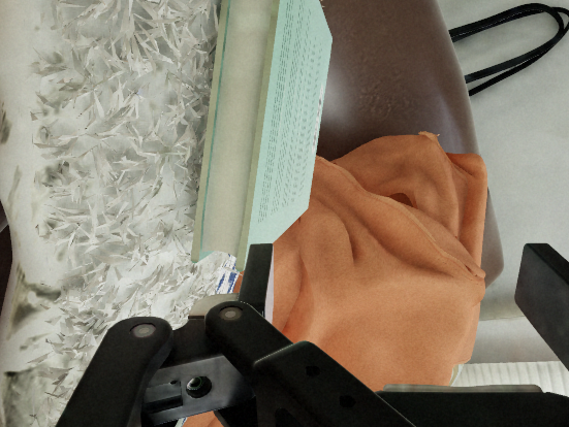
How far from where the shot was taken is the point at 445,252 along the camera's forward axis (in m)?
0.532

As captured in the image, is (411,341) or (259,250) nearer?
(259,250)

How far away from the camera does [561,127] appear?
1.101 metres

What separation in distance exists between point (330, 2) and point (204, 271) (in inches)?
17.62

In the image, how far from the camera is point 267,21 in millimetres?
216

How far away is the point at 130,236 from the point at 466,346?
2.090 feet

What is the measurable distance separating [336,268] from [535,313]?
0.355m

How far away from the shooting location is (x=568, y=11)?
1.099 meters

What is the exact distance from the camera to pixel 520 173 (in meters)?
1.125

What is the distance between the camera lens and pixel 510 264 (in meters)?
1.108

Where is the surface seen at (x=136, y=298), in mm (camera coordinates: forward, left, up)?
(258, 77, -44)

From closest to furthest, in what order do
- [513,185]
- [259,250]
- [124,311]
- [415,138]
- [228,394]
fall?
[228,394]
[259,250]
[124,311]
[415,138]
[513,185]

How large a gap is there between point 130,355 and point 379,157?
21.86 inches

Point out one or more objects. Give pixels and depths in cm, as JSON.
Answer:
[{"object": "teal book", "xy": [285, 45], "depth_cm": 23.8}]

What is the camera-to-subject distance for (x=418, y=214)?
0.536 metres

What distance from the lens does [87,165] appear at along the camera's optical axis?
0.219 metres

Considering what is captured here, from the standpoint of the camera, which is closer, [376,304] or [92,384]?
[92,384]

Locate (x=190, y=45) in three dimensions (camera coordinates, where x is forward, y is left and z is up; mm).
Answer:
(215, 41, 73)
